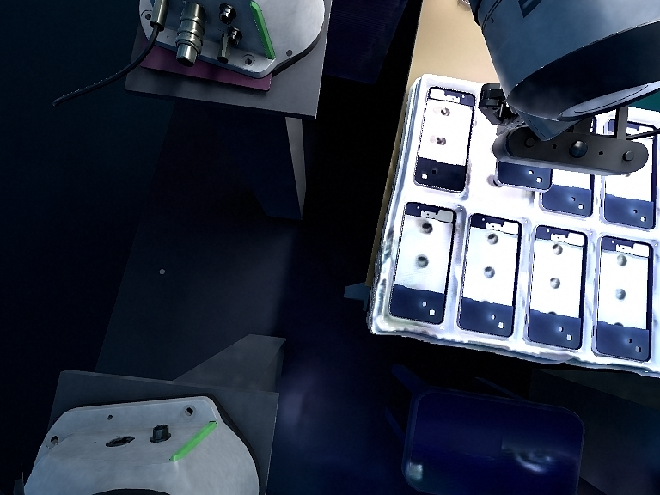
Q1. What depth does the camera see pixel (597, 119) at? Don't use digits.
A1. Five hundred eight millimetres

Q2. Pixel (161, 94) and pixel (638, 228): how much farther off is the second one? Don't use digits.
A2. Sixty-three millimetres

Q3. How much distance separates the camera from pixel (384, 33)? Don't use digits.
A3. Seven hundred eighty-nine millimetres

